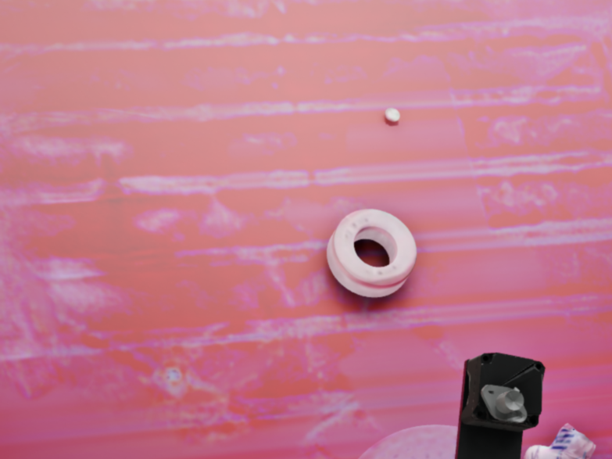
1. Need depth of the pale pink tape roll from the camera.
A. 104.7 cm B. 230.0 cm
A
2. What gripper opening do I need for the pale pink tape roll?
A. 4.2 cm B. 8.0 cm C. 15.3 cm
A
